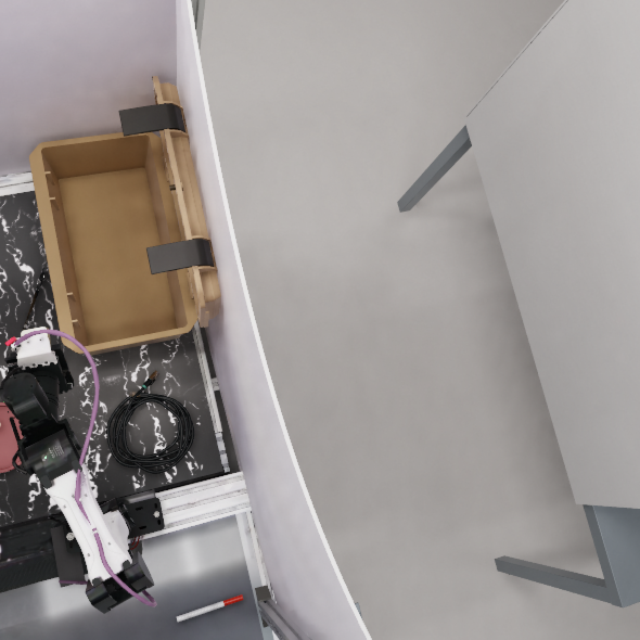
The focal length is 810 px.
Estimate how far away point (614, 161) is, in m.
1.601
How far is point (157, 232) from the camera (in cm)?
185.4
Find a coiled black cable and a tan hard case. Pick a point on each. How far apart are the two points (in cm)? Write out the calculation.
Coiled black cable: pixel (136, 398), depth ≈ 176.3 cm
Tan hard case: pixel (104, 243), depth ≈ 182.0 cm
Offset across the image ≈ 35.4 cm
Depth offset = 182.0 − 176.3 = 5.7 cm
Straight-line distance = √(offset across the image² + depth offset²) = √(35.4² + 5.7²) = 35.9 cm
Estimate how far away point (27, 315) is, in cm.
175.3
